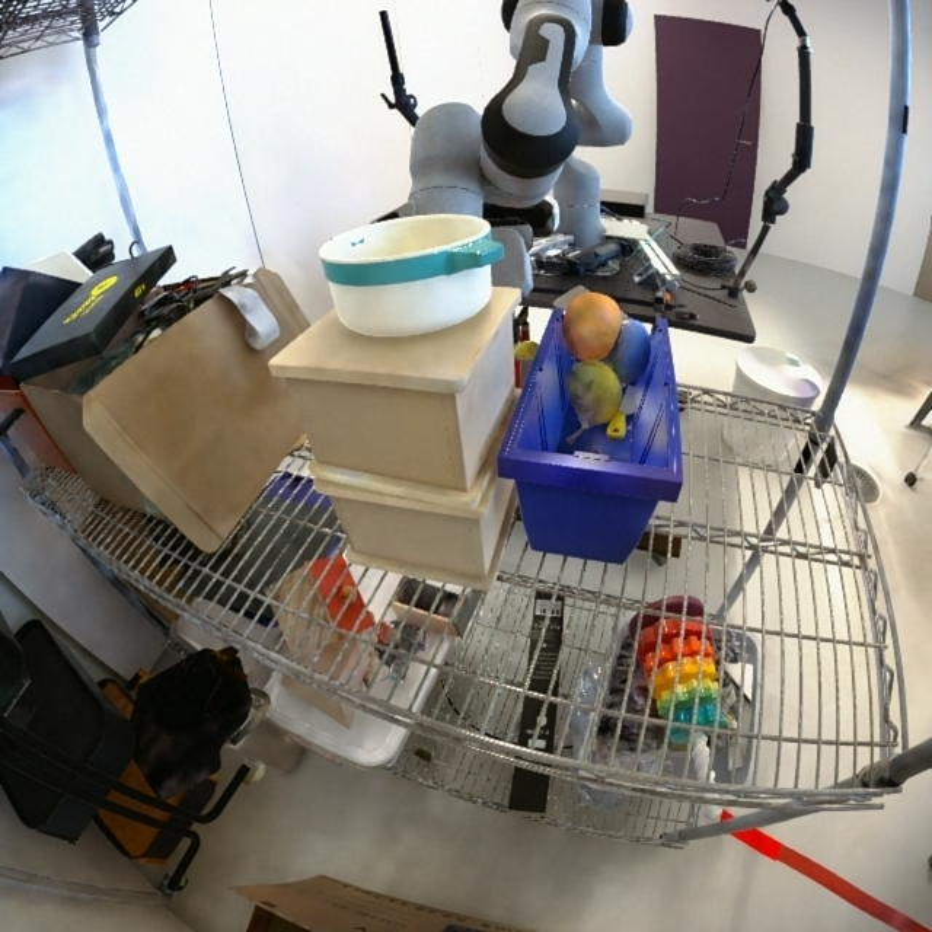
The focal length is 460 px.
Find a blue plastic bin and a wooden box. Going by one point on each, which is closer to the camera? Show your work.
Blue plastic bin: pixel (600, 497), depth ≈ 35.2 cm
Wooden box: pixel (399, 548), depth ≈ 41.3 cm
Compare the depths: 35.2 < 41.3
Closer: blue plastic bin
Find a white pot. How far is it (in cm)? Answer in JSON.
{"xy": [440, 283], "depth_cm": 28.2}
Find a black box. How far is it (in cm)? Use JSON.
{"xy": [102, 303], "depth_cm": 41.2}
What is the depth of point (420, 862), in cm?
71.5
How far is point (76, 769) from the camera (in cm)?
40.6
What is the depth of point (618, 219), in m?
1.071
